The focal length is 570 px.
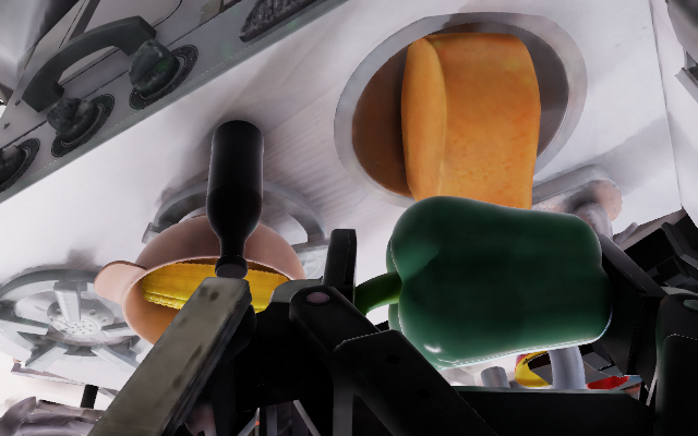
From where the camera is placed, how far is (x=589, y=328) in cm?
13.7

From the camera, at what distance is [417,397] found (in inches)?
3.28

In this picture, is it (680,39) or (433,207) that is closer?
(433,207)

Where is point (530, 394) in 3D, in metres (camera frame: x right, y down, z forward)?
(0.031, 0.030, 0.096)

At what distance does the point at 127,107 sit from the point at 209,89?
0.270 feet

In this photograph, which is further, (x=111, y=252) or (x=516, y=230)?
(x=111, y=252)

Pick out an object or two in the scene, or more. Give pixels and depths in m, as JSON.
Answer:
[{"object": "green toy pepper", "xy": [525, 270], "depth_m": 0.139}, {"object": "black bottle", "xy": [244, 180], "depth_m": 0.317}, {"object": "oven knob", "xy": [148, 81], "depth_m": 0.365}]

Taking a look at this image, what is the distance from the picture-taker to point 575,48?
0.337 metres

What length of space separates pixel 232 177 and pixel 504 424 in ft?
0.826

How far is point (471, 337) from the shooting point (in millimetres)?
132

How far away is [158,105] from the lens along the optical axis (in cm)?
34.5

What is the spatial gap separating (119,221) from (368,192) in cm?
18.1

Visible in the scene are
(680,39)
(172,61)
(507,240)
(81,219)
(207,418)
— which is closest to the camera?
(207,418)

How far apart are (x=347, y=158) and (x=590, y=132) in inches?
6.62

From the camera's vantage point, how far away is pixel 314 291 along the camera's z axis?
0.120 m

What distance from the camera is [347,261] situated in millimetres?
139

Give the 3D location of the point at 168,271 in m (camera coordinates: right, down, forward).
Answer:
(-0.120, 0.036, 0.376)

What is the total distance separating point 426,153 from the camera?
35.1cm
